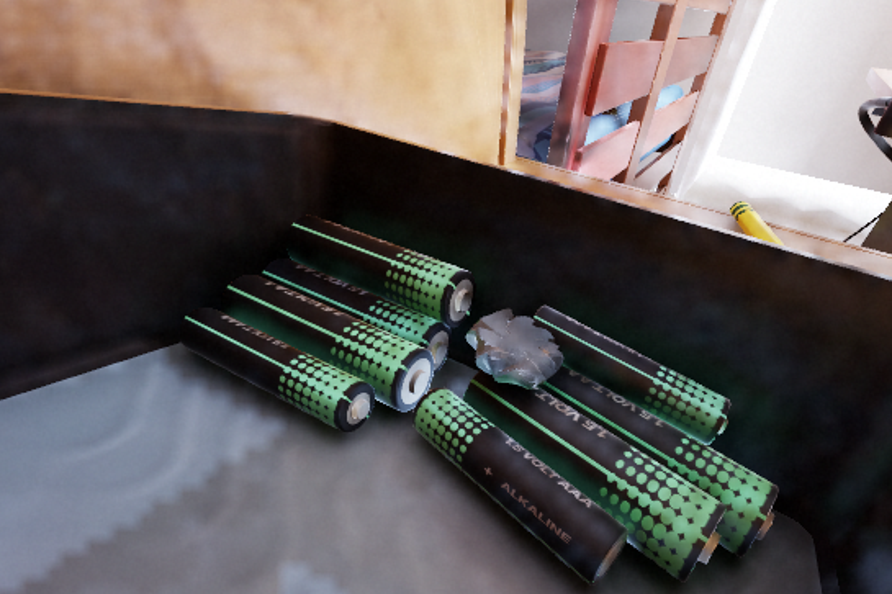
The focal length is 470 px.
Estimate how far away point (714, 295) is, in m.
0.096
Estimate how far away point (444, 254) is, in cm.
12.2
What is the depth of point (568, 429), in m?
0.084
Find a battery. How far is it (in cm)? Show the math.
Pixel: (239, 341)
Opposite edges: (265, 389), (287, 343)
Size in pixels = sqrt((287 - 265)^2 + (389 - 343)^2) = 51 px
True size: about 1.0 cm
Distance = focal length * true size / size in pixels = 470 * 1.0 / 51 = 9.2 cm
